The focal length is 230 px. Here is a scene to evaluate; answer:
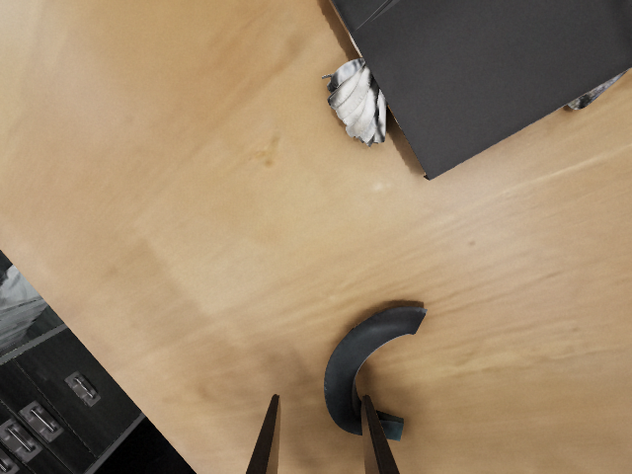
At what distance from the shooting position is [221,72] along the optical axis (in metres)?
0.094

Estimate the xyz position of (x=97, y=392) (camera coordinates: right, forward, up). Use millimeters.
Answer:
(-1234, 1313, -878)

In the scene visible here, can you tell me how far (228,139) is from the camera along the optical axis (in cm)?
10.2

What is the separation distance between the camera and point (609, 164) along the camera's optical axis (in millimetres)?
71

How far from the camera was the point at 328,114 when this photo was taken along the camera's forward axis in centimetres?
8.8

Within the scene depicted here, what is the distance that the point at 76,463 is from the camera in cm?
114.8

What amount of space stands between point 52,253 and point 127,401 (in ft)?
5.996

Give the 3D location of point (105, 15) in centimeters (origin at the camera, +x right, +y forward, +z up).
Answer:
(-9.0, 9.9, 9.5)

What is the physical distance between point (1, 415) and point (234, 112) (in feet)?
6.175

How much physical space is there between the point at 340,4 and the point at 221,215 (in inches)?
3.63

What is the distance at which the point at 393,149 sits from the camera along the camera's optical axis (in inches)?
3.38

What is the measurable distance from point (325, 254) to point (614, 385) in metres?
0.125

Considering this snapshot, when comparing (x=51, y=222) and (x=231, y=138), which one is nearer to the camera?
(x=231, y=138)

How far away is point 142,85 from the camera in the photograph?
4.14 inches

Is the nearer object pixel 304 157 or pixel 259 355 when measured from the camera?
pixel 304 157

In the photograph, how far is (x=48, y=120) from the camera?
0.418 ft

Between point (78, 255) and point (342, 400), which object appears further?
point (78, 255)
